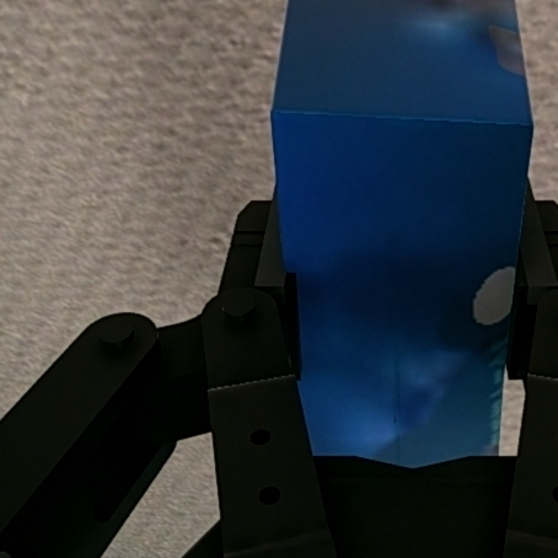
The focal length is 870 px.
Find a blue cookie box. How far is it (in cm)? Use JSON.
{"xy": [379, 321], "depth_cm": 15.3}
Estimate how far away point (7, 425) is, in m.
0.119
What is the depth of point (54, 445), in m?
0.116
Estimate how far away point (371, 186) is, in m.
0.138
